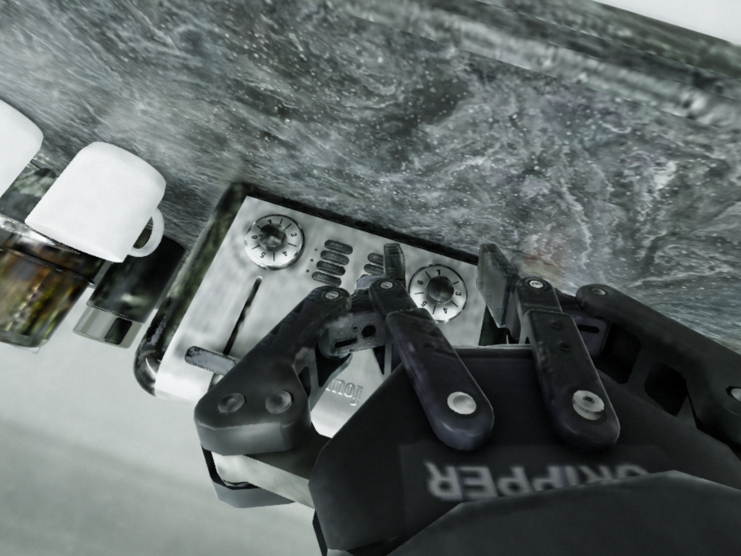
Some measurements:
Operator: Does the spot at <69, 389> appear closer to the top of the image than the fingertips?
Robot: No.
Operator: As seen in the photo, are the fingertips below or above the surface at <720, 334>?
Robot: The fingertips appear above the surface at <720, 334> in the photo.
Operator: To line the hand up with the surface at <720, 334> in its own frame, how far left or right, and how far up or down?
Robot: To center the surface at <720, 334> on the tool axis, the gripper moves 0.274 m to the right and 0.123 m down.
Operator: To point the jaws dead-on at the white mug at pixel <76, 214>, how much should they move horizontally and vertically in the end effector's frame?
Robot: Aligning the claw with the white mug at pixel <76, 214> in the end effector's frame takes 0.280 m to the left and 0.022 m down.
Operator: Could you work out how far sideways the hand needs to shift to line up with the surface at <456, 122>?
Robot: Taken left-right from the claw, the surface at <456, 122> is located 0.013 m to the right.
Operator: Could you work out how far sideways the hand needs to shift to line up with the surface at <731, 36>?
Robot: Taken left-right from the claw, the surface at <731, 36> is located 0.140 m to the right.
